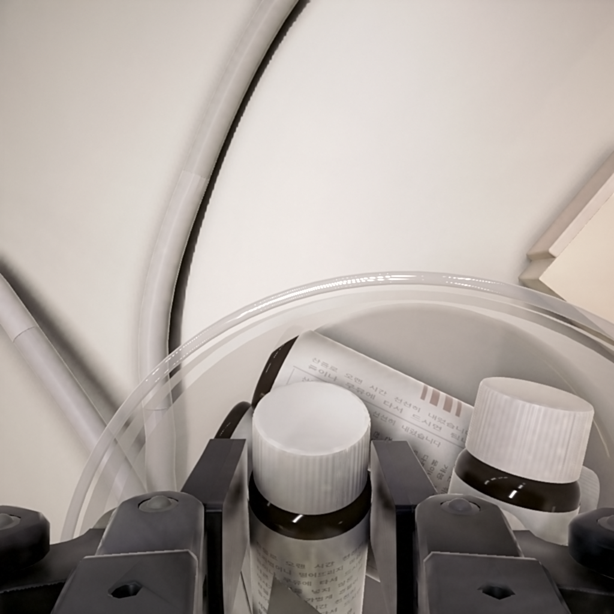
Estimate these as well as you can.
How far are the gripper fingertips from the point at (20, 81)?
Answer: approximately 13.4 centimetres
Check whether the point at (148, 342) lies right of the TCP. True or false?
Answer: false
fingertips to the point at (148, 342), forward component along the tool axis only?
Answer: approximately 3.4 centimetres
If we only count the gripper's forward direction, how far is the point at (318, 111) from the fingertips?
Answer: approximately 3.9 centimetres
